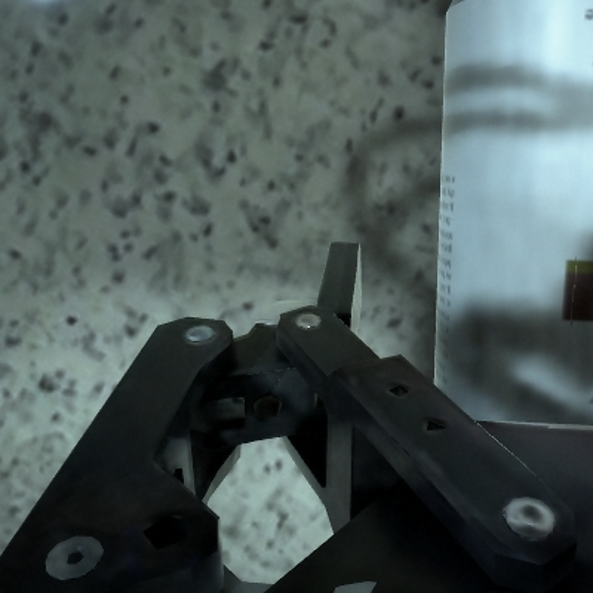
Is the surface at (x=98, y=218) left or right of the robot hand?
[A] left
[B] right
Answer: A
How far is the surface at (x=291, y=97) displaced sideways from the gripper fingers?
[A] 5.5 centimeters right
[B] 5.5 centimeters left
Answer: B
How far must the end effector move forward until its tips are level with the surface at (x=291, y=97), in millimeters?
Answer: 15 millimeters
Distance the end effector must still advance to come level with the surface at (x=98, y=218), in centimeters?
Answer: 0.6 centimeters
